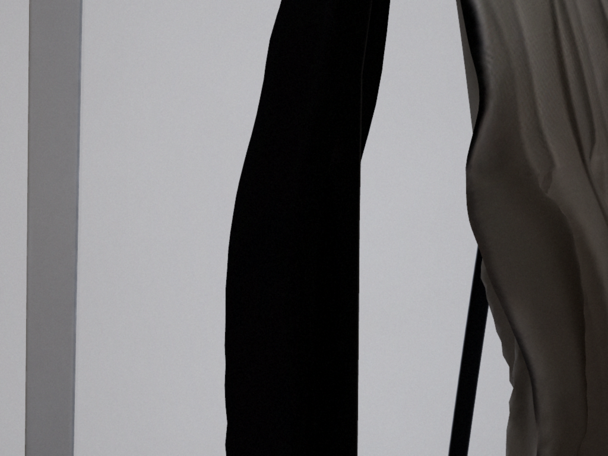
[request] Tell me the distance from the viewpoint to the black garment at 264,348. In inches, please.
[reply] 22.4 inches
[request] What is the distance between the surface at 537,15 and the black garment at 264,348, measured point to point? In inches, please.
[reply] 5.3 inches
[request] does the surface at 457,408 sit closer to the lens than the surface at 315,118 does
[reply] no
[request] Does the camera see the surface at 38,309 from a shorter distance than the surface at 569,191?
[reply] no
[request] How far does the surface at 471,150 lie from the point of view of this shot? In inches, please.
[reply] 22.0 inches
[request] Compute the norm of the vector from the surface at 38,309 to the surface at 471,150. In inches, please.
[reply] 47.0 inches
